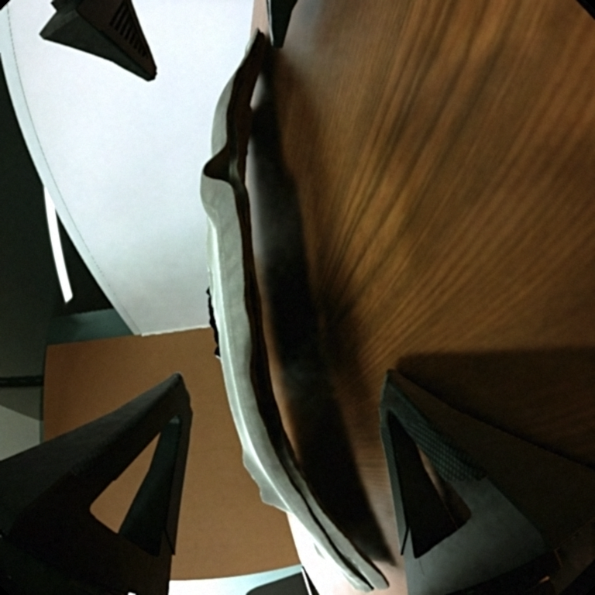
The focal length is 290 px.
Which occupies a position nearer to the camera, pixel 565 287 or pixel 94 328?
pixel 565 287

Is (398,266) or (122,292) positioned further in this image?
(122,292)

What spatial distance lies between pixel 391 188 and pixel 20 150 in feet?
2.166

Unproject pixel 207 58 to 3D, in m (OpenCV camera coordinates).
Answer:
(-0.129, -0.342, 0.293)

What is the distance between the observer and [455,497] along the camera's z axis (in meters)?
0.062

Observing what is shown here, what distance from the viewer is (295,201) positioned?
0.610 feet

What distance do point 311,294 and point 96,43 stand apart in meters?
0.187

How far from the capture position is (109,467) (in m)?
0.044

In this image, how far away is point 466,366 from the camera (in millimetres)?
61

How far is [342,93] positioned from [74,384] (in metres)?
1.068

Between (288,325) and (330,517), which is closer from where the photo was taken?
(330,517)

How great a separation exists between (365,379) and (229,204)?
103 millimetres

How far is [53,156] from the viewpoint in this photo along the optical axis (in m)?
0.320

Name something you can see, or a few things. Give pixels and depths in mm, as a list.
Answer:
- grey clothes (253, 403): 125 mm

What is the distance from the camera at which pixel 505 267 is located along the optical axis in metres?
0.048

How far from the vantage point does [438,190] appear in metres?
0.063

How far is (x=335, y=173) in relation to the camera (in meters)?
0.120

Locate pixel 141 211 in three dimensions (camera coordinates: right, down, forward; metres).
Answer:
(-0.310, -0.170, 0.492)
